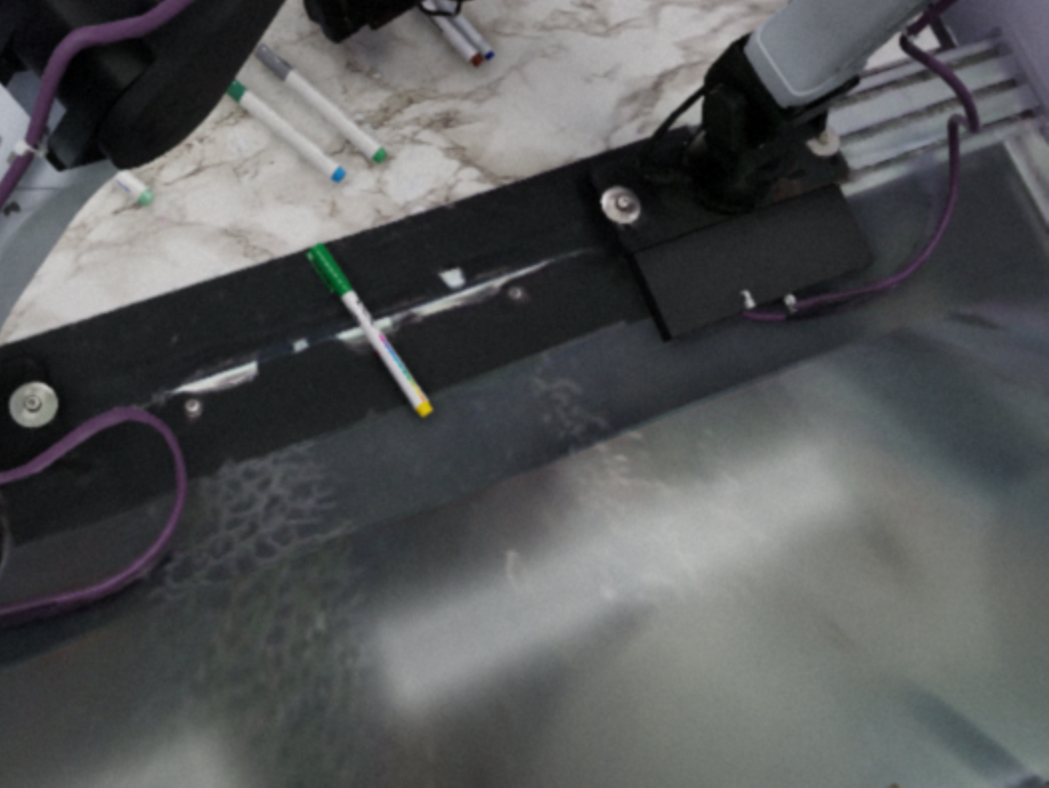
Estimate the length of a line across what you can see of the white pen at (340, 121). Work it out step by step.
Actual span ≈ 9.4 cm
Endpoints: (287, 74), (383, 159)
Span in pixels = sqrt((383 - 287)^2 + (159 - 74)^2) = 128 px
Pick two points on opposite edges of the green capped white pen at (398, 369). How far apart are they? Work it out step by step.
Actual span ≈ 10.2 cm
Endpoints: (347, 292), (428, 414)
Span in pixels = sqrt((428 - 347)^2 + (414 - 292)^2) = 146 px
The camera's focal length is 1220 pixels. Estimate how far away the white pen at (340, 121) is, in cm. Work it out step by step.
Depth = focal length * actual span / span in pixels = 1220 * 9.4 / 128 = 89.6 cm
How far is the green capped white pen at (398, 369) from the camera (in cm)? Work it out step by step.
Depth = focal length * actual span / span in pixels = 1220 * 10.2 / 146 = 85.2 cm
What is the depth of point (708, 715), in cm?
81.9
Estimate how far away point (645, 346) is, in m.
0.889
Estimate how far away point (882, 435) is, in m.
0.903
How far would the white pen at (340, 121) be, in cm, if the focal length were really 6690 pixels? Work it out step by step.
Depth = focal length * actual span / span in pixels = 6690 * 9.4 / 128 = 491.3 cm
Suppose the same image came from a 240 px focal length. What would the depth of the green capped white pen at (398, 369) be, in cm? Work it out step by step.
Depth = focal length * actual span / span in pixels = 240 * 10.2 / 146 = 16.8 cm
